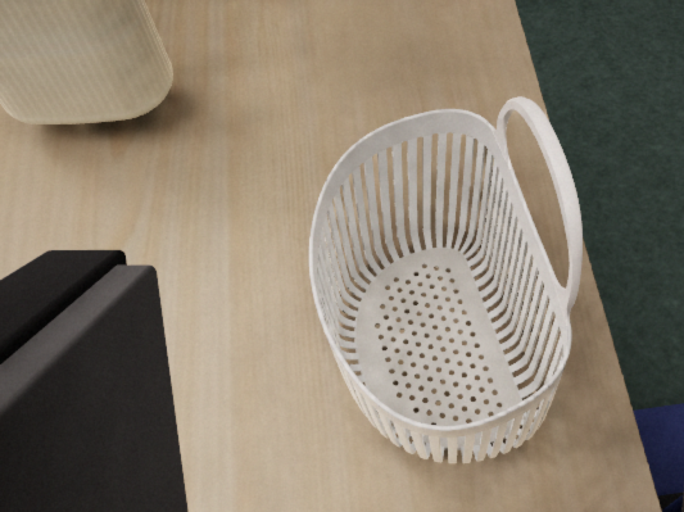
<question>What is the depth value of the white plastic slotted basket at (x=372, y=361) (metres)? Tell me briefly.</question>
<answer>Maybe 0.378 metres.</answer>
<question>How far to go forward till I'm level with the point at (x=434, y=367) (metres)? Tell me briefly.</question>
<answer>0.279 metres or so.</answer>
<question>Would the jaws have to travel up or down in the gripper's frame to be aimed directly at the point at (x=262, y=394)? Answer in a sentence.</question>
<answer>In the gripper's frame, pointing straight at the point at (x=262, y=394) requires the gripper to move down.</answer>
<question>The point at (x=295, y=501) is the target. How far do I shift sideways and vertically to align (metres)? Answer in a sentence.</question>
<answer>The move is 0.060 metres to the left and 0.184 metres down.</answer>
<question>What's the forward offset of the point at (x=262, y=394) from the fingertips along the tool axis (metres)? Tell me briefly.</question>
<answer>0.271 metres from the fingertips.</answer>
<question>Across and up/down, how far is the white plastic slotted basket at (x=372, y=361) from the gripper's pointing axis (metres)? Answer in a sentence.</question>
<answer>The in-plane displacement from the gripper axis to the white plastic slotted basket at (x=372, y=361) amounts to 0.027 metres to the left and 0.137 metres down.</answer>
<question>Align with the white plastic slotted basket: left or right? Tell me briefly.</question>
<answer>My answer: left.</answer>
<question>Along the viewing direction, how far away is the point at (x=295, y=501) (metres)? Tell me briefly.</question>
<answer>Estimated at 0.349 metres.</answer>
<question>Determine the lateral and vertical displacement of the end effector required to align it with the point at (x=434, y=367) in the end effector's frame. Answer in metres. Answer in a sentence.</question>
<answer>In the gripper's frame, pointing the fingers straight at the point at (x=434, y=367) calls for a shift of 0.004 metres to the right and 0.139 metres down.</answer>
